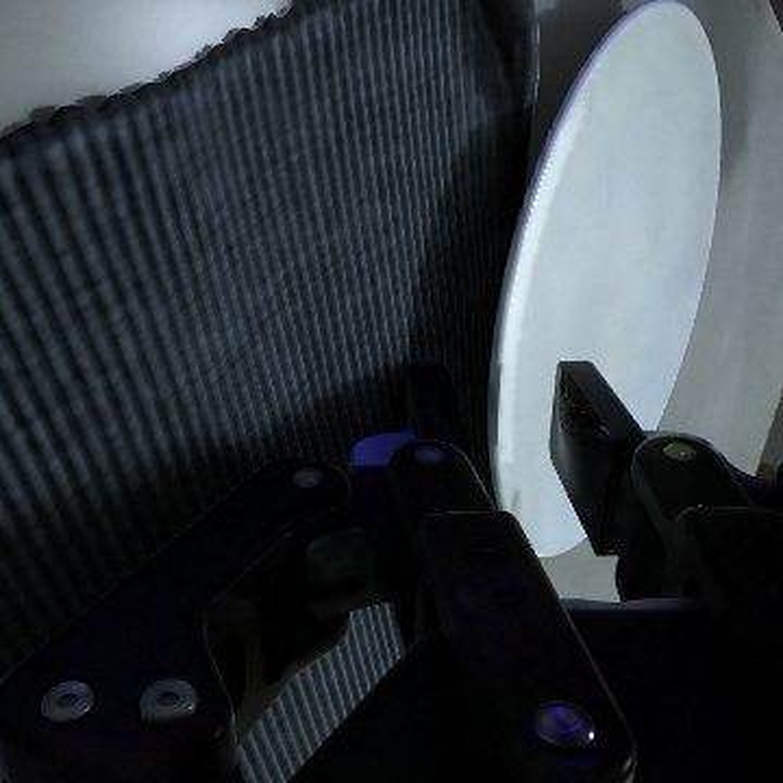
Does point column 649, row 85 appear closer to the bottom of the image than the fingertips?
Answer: no
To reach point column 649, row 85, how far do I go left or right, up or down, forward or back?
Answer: right 4.4 centimetres, then up 5.6 centimetres, then forward 6.2 centimetres
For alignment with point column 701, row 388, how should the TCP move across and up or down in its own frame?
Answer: right 12.4 centimetres, then down 7.3 centimetres
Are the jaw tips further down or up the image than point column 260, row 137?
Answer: down
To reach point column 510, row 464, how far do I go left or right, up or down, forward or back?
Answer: right 0.7 centimetres, then down 1.9 centimetres, then forward 1.0 centimetres
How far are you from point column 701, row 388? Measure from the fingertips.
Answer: about 22.3 centimetres
